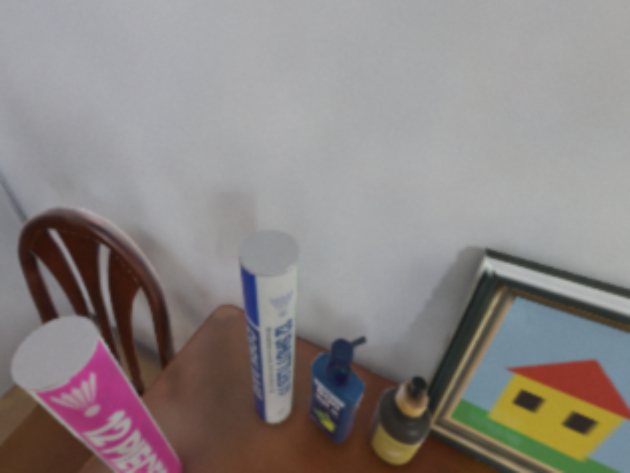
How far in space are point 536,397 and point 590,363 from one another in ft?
0.301

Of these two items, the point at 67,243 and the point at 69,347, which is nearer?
the point at 69,347

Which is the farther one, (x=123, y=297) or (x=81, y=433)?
(x=123, y=297)

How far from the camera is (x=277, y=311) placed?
394 millimetres

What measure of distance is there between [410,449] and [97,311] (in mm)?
742

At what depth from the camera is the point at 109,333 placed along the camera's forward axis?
82.3 cm

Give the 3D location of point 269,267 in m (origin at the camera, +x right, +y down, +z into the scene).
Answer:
(-0.055, 0.033, 0.352)

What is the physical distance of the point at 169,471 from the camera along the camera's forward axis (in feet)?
1.604

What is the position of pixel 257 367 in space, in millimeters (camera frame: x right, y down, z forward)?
(-93, 190, 490)

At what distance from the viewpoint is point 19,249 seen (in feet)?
2.322

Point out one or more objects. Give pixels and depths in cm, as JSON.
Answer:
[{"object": "dark pump bottle", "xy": [396, 443], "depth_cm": 53.1}, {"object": "blue pump bottle", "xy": [330, 413], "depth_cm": 54.5}, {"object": "dark wooden chair", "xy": [87, 225], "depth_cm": 62.5}]

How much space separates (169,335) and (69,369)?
1.720 feet

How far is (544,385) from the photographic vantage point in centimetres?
50.8

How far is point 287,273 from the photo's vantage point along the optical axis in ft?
1.178

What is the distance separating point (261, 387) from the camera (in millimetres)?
527

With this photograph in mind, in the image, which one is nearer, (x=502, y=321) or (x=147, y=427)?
(x=147, y=427)

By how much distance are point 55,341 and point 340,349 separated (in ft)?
1.071

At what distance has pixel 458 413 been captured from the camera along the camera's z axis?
0.596 meters
